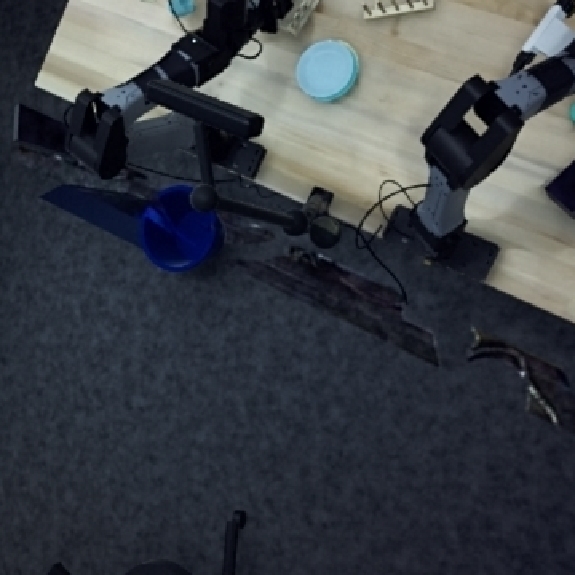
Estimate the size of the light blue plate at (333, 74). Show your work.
Physical size ≈ 11.3 cm
Edge pixels: (303, 90), (346, 48)
Size in pixels = √((346 − 303)² + (90 − 48)²) = 60 px
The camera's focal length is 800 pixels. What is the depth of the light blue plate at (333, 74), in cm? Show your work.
Depth = focal length × physical size / size in pixels = 800 × 11.3 / 60 = 150.7 cm
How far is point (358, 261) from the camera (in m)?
2.393
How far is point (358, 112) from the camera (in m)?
1.542
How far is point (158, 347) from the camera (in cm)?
266.7
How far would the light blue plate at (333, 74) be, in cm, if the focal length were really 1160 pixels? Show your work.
Depth = focal length × physical size / size in pixels = 1160 × 11.3 / 60 = 218.5 cm
